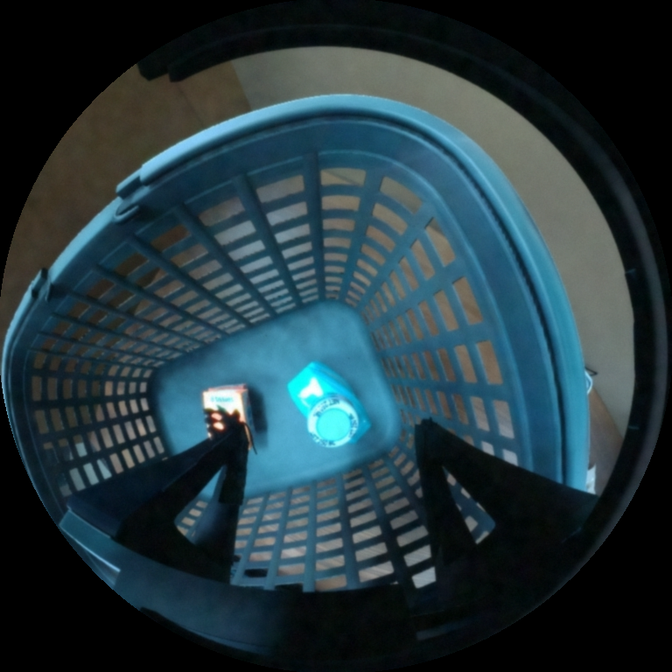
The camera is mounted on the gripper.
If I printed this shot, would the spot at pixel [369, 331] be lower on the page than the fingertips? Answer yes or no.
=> no
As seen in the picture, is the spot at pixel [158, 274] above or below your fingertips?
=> above
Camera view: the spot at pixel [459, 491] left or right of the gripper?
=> right
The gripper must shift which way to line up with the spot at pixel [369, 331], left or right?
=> right
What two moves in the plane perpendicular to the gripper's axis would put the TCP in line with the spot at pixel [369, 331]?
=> right by 4.9 centimetres / down by 2.2 centimetres
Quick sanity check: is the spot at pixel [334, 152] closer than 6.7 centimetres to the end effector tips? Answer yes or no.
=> no
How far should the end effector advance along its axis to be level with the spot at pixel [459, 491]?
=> approximately 1.5 centimetres
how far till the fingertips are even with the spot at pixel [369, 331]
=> approximately 20.2 centimetres
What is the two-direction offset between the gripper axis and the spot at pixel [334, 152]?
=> right by 0.3 centimetres / up by 13.0 centimetres
